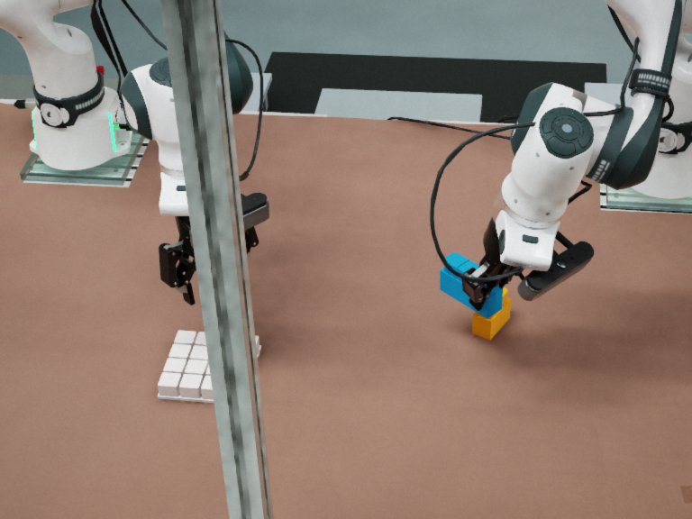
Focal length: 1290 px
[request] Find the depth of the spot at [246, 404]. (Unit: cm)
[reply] 130
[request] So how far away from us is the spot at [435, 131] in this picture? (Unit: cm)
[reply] 243
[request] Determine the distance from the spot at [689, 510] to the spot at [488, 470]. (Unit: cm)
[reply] 26
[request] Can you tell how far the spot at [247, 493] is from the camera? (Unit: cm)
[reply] 140
